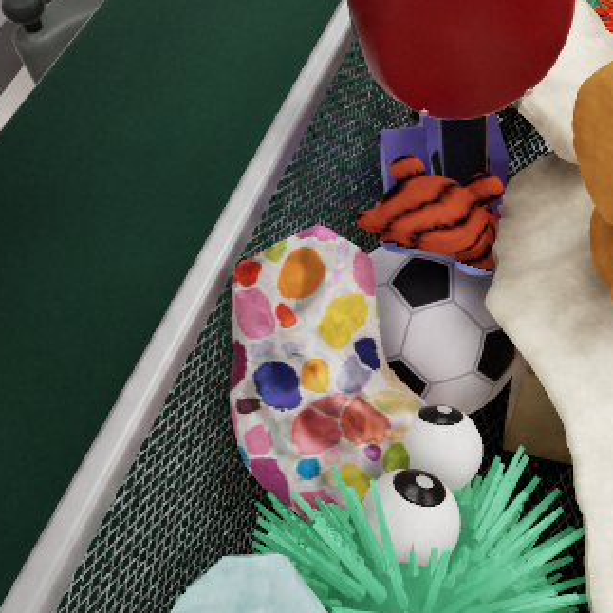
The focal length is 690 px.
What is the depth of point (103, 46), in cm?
36.8
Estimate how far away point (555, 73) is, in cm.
19.5
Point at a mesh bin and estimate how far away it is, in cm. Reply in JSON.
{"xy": [31, 594], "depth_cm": 13.9}
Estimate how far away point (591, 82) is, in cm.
14.3
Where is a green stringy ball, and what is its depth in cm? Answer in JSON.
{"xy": [435, 593], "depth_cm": 14.0}
